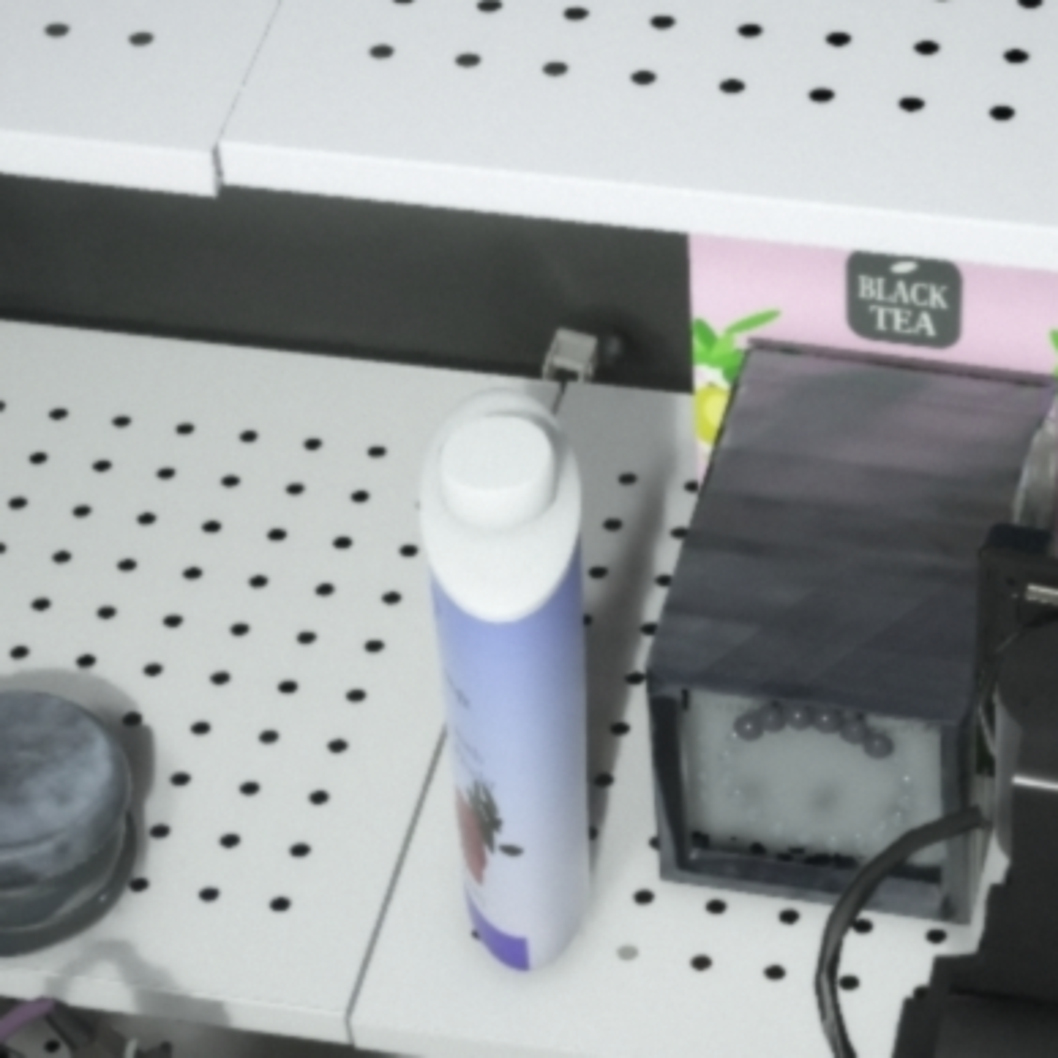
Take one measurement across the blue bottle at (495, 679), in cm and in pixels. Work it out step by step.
Actual span ~ 4.9 cm
Opposite edges: (442, 681), (585, 676)
Apparent span = sqrt((585 - 442)**2 + (681 - 676)**2) = 143 px
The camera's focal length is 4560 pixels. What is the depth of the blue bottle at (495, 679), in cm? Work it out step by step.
Distance from the camera = focal length * actual span / apparent span = 4560 * 4.9 / 143 = 156.3 cm
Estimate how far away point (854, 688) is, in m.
1.54
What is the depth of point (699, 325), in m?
1.67
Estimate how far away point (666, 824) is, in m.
1.60
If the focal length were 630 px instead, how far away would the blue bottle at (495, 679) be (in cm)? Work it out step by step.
Distance from the camera = focal length * actual span / apparent span = 630 * 4.9 / 143 = 21.6 cm
